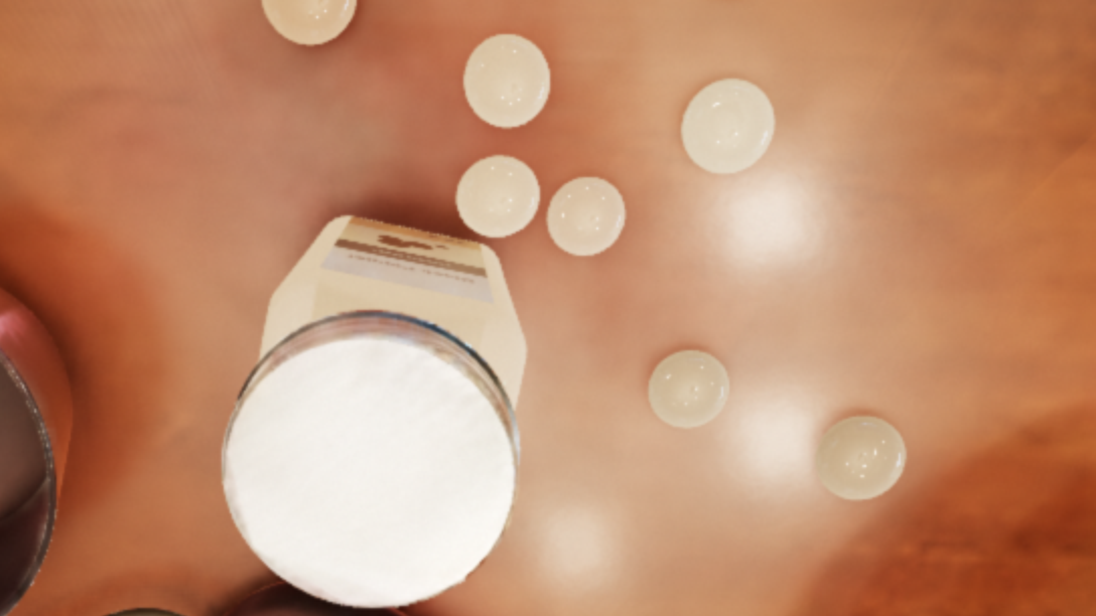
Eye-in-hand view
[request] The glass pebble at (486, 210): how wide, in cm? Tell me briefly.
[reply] The width across the glass pebble at (486, 210) works out to 2 cm.
